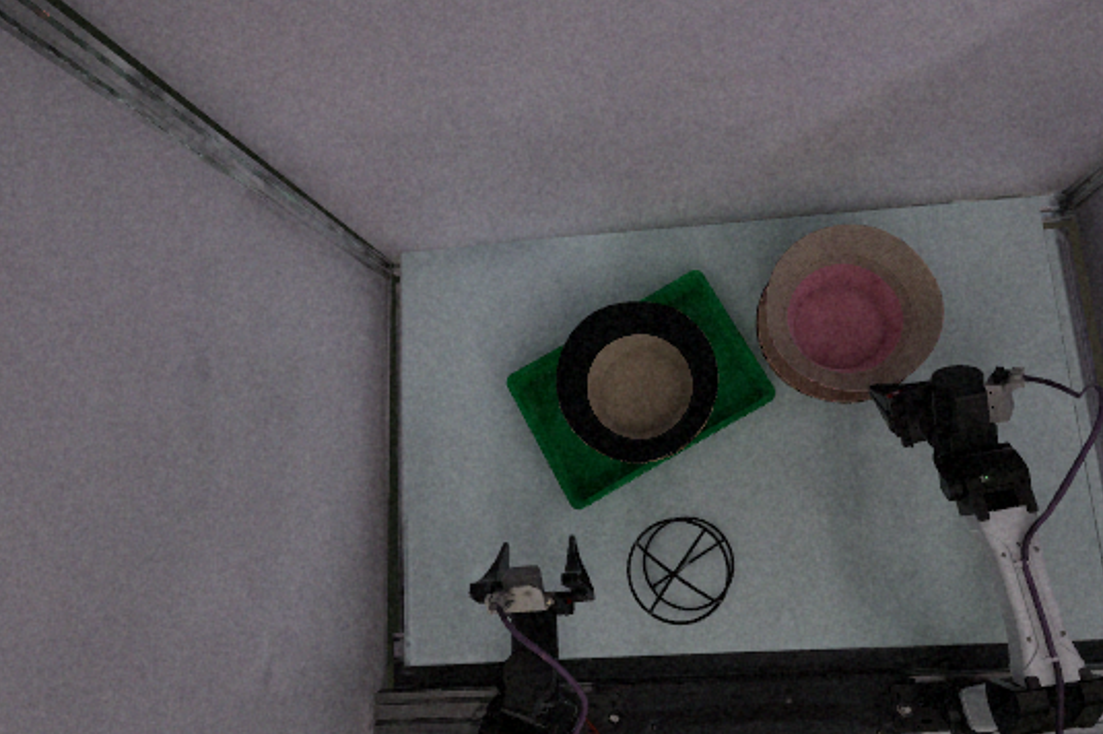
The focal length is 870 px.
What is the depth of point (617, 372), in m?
1.45
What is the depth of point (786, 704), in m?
1.34
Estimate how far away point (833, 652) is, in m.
1.36
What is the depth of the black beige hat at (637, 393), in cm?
133.2
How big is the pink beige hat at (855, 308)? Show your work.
Real span ≈ 24.7 cm
Opposite edges: (765, 308), (943, 308)
Span in pixels = 943 - 765 = 178 px
